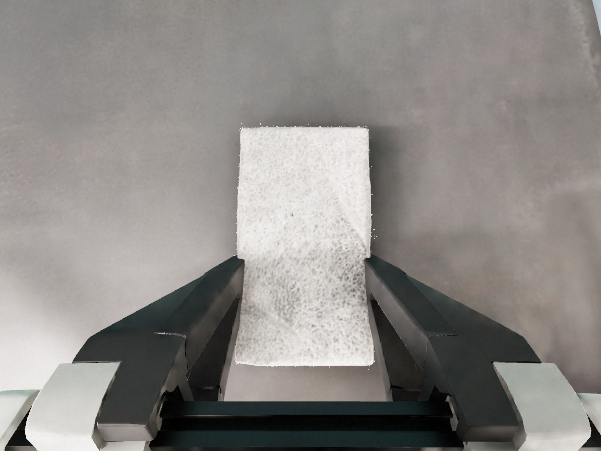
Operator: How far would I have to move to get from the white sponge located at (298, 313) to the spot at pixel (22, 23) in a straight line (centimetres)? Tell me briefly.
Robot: Just about 22 cm.
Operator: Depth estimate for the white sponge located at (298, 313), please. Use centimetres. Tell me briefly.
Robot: Depth: 14 cm.
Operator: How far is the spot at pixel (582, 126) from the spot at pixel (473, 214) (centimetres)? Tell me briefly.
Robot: Roughly 8 cm.
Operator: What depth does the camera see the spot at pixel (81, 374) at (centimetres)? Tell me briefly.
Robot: 8 cm from the camera.
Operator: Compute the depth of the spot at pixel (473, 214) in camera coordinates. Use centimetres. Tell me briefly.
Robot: 17 cm, roughly.
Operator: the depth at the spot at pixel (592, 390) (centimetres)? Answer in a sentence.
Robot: Its depth is about 16 cm.
